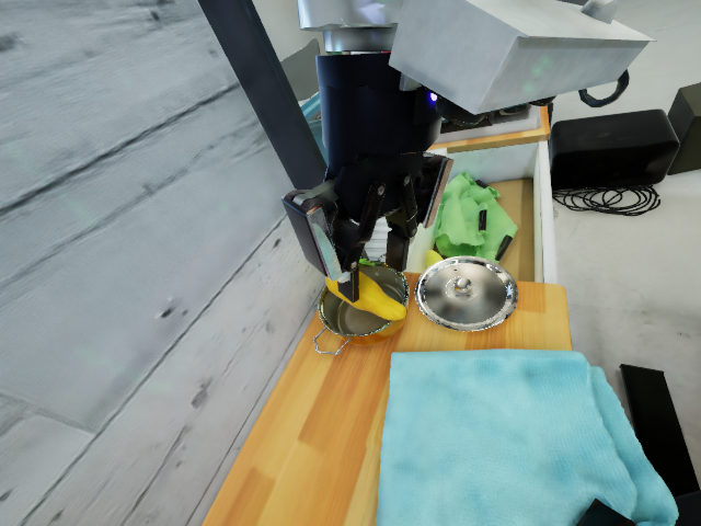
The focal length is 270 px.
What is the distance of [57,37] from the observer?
13.3 cm

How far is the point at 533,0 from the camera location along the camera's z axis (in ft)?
0.316

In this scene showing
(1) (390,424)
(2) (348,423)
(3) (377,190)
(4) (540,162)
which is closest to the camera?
(3) (377,190)

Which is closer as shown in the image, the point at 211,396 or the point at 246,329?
the point at 211,396

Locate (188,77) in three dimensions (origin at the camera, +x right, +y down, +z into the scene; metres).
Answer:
(-0.112, -0.129, 0.187)

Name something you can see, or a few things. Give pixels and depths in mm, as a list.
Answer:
- black case (655, 148): 919 mm
- silver pot lid (467, 284): 272 mm

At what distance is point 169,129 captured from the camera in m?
0.180

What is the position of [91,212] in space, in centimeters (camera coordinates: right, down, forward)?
(-14.4, -2.8, 15.0)

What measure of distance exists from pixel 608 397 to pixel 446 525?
137mm

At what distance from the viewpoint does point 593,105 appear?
0.207 meters

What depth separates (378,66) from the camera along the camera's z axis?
12.4 cm

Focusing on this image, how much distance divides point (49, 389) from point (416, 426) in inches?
8.67

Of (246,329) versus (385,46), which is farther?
(246,329)

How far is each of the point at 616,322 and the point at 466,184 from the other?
61.6cm

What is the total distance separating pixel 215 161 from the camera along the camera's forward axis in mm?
209

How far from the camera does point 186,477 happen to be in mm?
202

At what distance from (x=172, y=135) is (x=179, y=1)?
0.283 ft

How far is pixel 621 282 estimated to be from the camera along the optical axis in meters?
0.800
